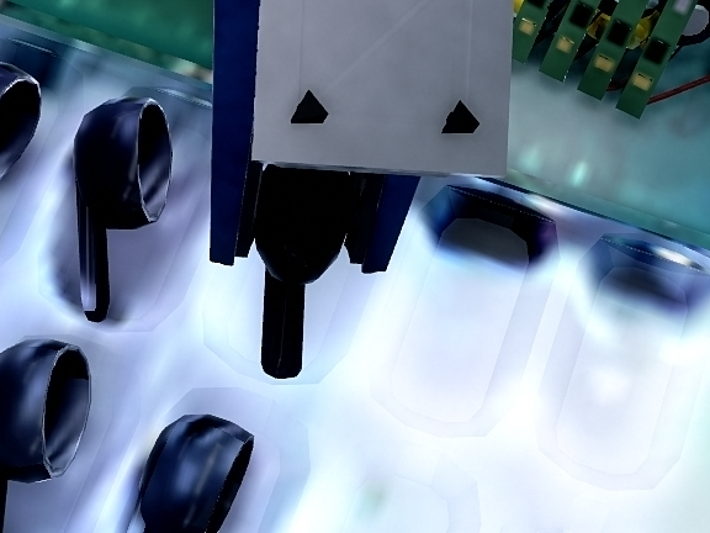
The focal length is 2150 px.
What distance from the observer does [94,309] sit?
0.33m

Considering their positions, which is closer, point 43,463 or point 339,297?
point 43,463

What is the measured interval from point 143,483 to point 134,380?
20mm

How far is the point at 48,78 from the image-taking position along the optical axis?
34.9cm

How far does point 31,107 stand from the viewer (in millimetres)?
341

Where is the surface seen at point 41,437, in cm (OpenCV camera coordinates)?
(-4.5, 2.4, 30.6)

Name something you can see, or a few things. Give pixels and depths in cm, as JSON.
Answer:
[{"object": "earbud shell", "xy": [197, 473], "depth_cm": 30.5}]

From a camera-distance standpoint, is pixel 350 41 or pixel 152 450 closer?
pixel 350 41

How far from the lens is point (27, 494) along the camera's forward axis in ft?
1.04

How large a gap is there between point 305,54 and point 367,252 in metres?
0.11

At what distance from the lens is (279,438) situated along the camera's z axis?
324 mm

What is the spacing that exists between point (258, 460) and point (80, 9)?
3.63 inches

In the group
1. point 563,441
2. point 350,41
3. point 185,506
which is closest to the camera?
point 350,41

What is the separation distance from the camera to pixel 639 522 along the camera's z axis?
32.1 centimetres

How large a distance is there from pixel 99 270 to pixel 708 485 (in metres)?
0.10

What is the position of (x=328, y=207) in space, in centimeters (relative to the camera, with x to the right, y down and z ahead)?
(-0.4, -0.9, 34.0)

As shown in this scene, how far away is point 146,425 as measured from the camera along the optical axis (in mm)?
319

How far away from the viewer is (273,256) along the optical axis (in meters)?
0.33
